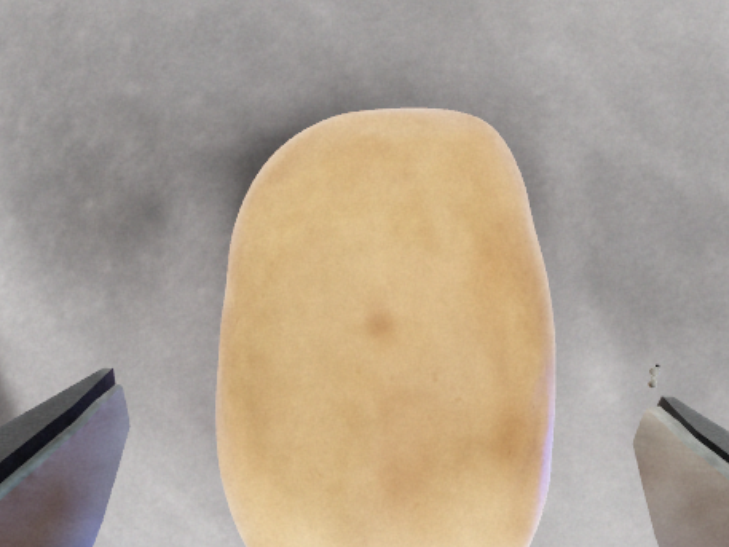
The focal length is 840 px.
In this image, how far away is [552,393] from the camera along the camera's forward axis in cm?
13.1

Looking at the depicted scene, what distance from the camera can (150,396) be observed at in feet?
0.589

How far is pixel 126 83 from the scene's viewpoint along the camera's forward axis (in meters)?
0.175

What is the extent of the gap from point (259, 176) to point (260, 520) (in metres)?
0.054

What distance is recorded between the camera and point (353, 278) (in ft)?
0.372

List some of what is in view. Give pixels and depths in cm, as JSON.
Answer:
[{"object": "brown potato vegetable", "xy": [447, 399], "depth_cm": 11.3}]

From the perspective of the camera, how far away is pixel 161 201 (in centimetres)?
17.5

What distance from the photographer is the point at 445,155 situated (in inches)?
4.59

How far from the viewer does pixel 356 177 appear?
0.380 feet

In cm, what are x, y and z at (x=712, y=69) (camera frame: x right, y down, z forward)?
(6.9, -4.2, 15.6)

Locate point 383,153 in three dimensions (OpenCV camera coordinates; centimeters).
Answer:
(0.3, -1.7, 11.7)

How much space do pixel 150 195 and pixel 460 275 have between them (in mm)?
87

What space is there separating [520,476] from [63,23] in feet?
0.449

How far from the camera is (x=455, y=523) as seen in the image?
0.118m

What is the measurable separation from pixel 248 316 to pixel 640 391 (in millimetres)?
86
